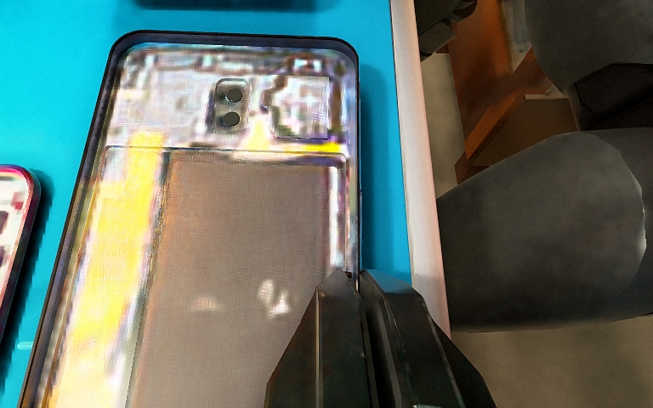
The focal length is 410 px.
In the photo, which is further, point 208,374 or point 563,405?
point 563,405

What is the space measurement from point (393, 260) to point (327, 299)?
0.054 metres

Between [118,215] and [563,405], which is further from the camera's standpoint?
[563,405]

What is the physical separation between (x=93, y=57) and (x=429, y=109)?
3.072 ft

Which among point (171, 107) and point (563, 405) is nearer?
point (171, 107)

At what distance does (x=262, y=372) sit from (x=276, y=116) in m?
0.071

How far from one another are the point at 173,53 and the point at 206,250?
0.066 metres

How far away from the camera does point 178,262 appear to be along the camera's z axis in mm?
109

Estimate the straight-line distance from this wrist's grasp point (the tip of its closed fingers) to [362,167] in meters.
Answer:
0.043

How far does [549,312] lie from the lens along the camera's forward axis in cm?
19.8

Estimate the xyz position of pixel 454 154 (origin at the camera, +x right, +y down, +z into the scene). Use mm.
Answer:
(300, -116, 961)

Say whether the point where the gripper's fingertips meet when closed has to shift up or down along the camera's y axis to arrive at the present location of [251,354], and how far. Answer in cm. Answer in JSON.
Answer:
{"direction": "down", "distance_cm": 1.8}

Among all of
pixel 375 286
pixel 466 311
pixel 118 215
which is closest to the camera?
pixel 375 286

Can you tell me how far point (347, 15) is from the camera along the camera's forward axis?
16.0 cm

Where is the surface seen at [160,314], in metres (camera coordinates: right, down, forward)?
(-0.042, 0.028, 0.104)

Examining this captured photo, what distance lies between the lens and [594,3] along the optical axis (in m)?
0.181

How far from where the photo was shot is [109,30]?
0.153 m

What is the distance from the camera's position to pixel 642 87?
0.190 meters

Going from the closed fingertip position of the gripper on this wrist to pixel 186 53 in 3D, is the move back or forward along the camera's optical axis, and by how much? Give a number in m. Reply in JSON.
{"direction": "forward", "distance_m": 0.024}

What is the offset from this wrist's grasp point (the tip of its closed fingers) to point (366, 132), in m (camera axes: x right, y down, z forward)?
(0.005, -0.044, 0.034)

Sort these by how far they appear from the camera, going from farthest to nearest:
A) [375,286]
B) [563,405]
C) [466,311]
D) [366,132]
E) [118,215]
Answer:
[563,405] > [466,311] > [366,132] > [118,215] > [375,286]

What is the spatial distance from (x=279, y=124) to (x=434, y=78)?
100.3cm

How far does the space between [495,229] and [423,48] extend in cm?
22.5

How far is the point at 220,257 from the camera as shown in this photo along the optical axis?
0.110 m

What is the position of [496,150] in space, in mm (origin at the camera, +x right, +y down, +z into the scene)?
(321, -100, 772)

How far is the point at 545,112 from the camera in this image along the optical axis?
655 mm

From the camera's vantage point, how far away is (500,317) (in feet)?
0.727
